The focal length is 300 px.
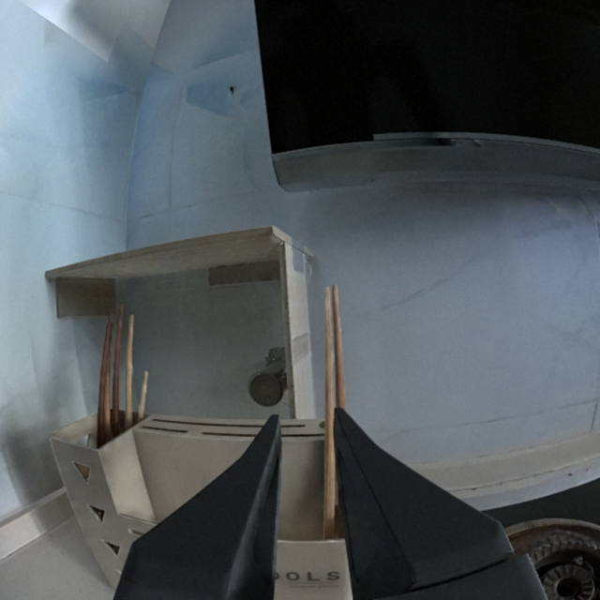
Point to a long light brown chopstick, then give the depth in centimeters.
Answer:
(128, 422), 21.5 centimeters

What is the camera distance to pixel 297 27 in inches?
8.64

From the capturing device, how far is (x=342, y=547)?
5.26 inches

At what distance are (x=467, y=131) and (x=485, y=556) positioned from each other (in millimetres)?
309

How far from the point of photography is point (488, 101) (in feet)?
0.68

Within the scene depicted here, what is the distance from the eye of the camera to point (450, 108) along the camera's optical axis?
22.0 centimetres

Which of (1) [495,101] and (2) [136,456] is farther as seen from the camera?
(1) [495,101]

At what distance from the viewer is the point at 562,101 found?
0.593ft

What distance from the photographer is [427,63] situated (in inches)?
8.23

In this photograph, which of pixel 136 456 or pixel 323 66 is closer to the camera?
pixel 136 456

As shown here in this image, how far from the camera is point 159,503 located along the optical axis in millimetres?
184

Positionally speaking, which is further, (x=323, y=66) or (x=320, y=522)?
(x=323, y=66)

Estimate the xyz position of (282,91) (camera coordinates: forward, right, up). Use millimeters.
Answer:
(247, -17, 206)

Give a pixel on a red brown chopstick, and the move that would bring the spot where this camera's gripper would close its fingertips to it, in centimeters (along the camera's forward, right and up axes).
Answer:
[101, 440], offset (9.5, -17.6, -7.6)

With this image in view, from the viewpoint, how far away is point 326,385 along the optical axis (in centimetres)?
17.8

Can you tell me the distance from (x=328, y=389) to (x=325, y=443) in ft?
0.12

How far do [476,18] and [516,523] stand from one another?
21.27 inches

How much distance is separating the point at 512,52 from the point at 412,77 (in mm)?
129

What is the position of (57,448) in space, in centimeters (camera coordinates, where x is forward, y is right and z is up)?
(14.7, -17.4, -10.7)
